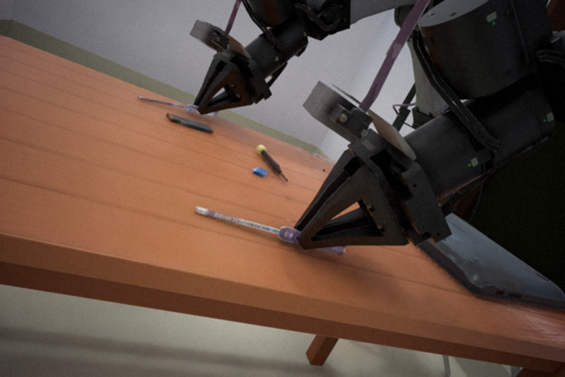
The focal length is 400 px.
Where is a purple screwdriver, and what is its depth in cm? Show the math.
Position in the image: (284, 231)
Endpoints: (195, 207), (296, 236)
Size in the image = sqrt((296 - 195)^2 + (236 - 207)^2) = 105 px
Physical size ≈ 8.3 cm
Distance = focal length * physical size / size in the image = 400 * 8.3 / 105 = 31.6 cm
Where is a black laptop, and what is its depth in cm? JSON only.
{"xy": [441, 262], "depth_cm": 44.0}
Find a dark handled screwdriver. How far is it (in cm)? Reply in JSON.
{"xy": [265, 155], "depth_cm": 53.1}
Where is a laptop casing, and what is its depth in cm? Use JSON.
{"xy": [519, 277], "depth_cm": 45.5}
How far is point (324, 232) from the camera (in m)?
0.333
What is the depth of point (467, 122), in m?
0.279
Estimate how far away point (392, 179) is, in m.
0.310
